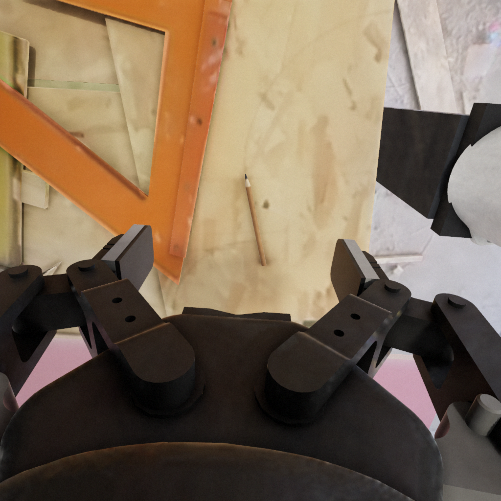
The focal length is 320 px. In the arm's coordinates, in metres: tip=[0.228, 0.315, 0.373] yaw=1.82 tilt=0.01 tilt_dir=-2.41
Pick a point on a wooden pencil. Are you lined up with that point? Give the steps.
Wooden pencil: at (260, 253)
Going straight down, the gripper lands at: (253, 152)
Error right in the image ≈ 0.020 m
Error up in the image ≈ -0.137 m
Image right, in the arm's axes = (cos(yaw), sin(yaw)) = (cos(1.82), sin(1.82)) = (-0.247, 0.969)
Image up, in the arm's axes = (-sin(yaw), cos(yaw)) = (-0.969, -0.247)
Move = error right × image right + error up × image up = 0.020 × (-0.247, 0.969) + (-0.137) × (-0.969, -0.247) = (0.128, 0.053) m
New position = tip + move = (0.228, 0.315) + (0.128, 0.053) = (0.356, 0.368) m
Length of the move = √(0.128² + 0.053²) = 0.139 m
Lined up (within 0.02 m)? 0.139 ≥ 0.02, so no
